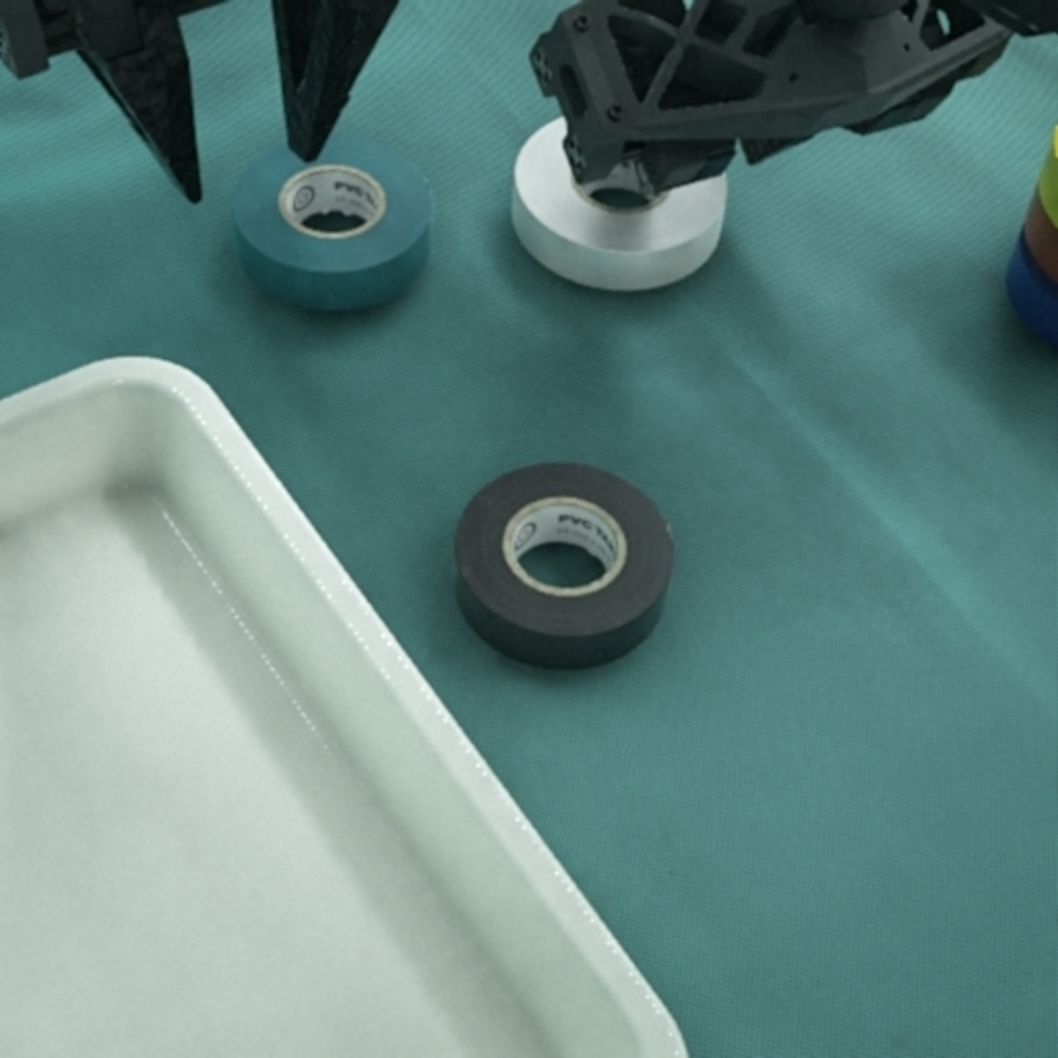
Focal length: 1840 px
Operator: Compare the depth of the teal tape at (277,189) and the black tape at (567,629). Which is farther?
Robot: The teal tape.
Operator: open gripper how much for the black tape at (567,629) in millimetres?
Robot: 66 mm.
